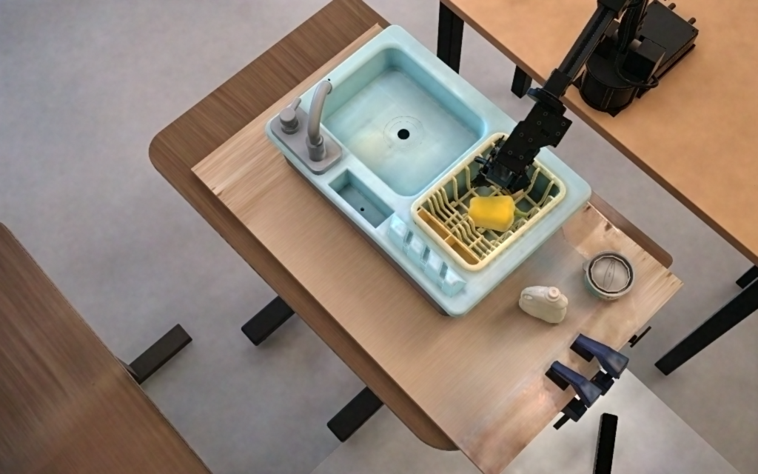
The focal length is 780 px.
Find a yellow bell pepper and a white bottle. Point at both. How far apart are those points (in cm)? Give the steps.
Yellow bell pepper: at (500, 212), depth ≈ 105.2 cm
White bottle: at (548, 306), depth ≈ 101.4 cm
Offset across the image ≈ 13.4 cm
Depth offset = 105.2 - 101.4 = 3.8 cm
Distance = sqrt(offset across the image^2 + depth offset^2) = sqrt(13.4^2 + 3.8^2) = 13.9 cm
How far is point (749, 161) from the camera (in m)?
1.17
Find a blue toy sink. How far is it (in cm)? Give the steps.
Pixel: (388, 143)
Opposite edges: (357, 232), (488, 100)
Span in the image = sqrt((488 - 357)^2 + (232 - 100)^2) = 186 px
Actual span ≈ 26.7 cm
Distance from the camera = focal length * actual span / span in the image = 780 * 26.7 / 186 = 112.0 cm
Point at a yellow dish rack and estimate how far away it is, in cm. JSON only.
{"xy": [440, 231], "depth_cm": 107.8}
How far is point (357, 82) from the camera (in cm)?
116.9
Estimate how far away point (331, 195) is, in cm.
106.6
